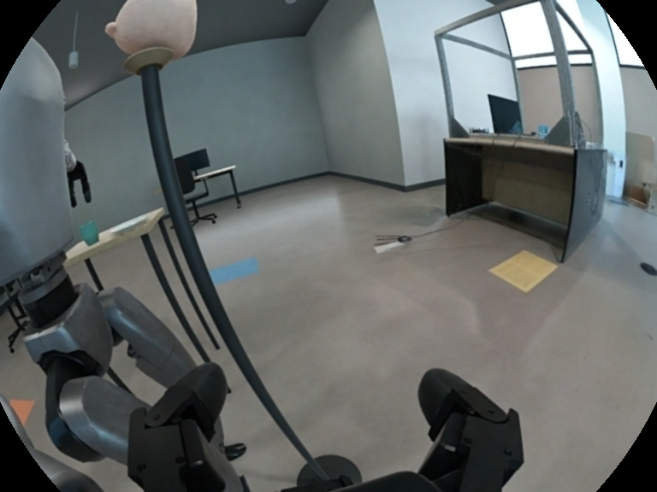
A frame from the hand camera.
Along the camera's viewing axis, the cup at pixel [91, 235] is 20.0 inches out.
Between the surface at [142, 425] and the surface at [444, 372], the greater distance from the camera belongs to the surface at [444, 372].
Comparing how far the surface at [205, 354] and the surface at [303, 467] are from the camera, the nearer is the surface at [303, 467].
